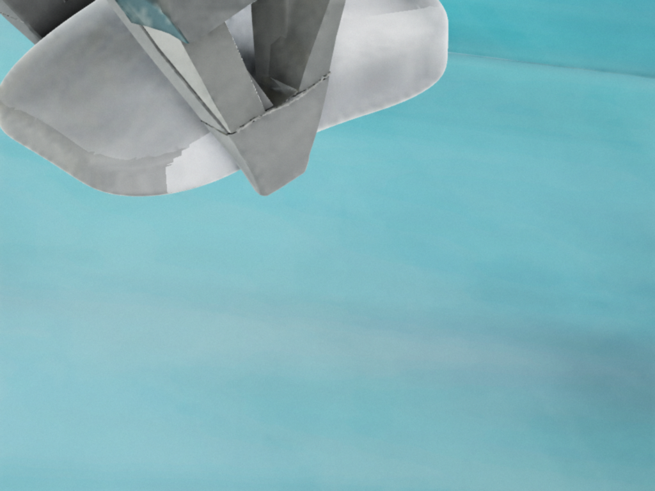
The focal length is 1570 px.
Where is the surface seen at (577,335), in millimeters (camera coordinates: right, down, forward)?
(79, 29, 498)

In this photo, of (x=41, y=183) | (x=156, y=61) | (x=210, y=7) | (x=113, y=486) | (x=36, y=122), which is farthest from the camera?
(x=41, y=183)

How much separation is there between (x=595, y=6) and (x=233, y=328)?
0.846ft

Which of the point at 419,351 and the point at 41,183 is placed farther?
the point at 41,183

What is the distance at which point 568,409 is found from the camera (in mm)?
472

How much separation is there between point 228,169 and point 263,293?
17.4 cm

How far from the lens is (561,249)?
530 mm

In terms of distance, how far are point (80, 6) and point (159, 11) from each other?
4.29 inches

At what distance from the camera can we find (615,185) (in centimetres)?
56.1

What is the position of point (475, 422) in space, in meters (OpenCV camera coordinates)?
(0.044, 0.052, 0.463)

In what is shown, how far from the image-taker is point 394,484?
44.0 centimetres

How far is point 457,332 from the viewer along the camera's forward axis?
0.49m

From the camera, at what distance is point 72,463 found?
1.417 ft

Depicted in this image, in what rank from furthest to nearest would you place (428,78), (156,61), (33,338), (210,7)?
1. (33,338)
2. (428,78)
3. (156,61)
4. (210,7)

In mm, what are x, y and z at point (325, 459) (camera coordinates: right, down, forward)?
(-1, 61, 444)

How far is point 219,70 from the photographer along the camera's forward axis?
0.29 m

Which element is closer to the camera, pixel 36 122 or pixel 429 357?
pixel 36 122

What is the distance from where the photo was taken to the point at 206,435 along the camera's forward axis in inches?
17.56

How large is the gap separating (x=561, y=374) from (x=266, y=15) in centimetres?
21.3

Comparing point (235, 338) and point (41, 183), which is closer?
point (235, 338)

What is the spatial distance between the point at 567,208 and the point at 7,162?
19.3cm

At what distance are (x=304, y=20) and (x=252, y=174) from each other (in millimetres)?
36

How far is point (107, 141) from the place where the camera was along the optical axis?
1.044 ft
